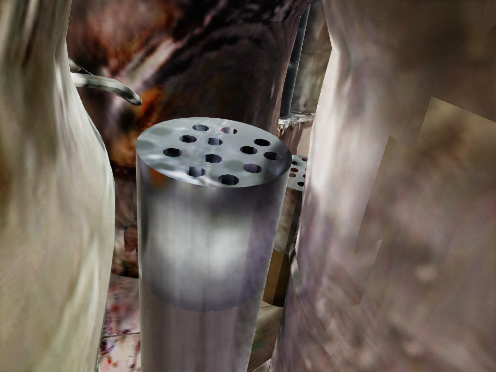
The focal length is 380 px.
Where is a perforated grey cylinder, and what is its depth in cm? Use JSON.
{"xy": [214, 168], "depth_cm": 22.6}
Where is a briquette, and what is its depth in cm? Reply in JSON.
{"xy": [164, 342], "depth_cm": 28.5}
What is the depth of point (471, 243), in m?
0.161
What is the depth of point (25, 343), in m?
0.123
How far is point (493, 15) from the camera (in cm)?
12.0
